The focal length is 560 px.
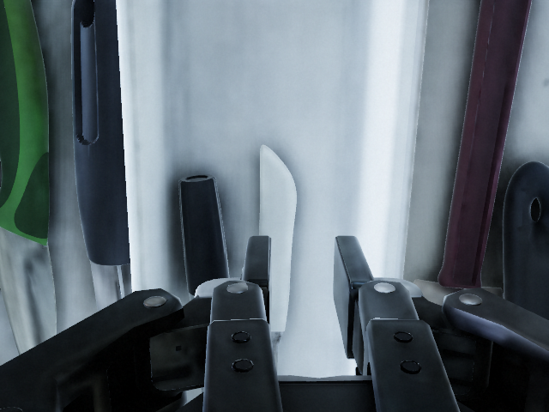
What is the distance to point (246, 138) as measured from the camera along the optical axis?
0.240m

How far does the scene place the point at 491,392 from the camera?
0.129 m

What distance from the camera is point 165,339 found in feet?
0.397

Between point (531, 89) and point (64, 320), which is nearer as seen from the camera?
point (531, 89)

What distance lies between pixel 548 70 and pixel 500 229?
0.233 feet

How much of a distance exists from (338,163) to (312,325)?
7.9 centimetres

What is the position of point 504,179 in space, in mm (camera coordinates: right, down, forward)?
(102, -12, 247)

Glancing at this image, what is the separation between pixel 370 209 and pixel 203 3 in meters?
0.106

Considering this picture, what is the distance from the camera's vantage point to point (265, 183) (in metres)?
0.239

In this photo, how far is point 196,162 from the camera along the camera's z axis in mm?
243

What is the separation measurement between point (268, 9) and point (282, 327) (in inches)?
5.52

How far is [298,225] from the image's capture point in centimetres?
25.1

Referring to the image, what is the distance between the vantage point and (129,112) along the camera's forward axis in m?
0.195

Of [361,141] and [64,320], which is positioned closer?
[361,141]

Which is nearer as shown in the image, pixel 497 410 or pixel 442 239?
pixel 497 410

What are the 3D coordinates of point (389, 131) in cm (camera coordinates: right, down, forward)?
(4.1, -2.6, 19.9)

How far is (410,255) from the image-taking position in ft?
0.841
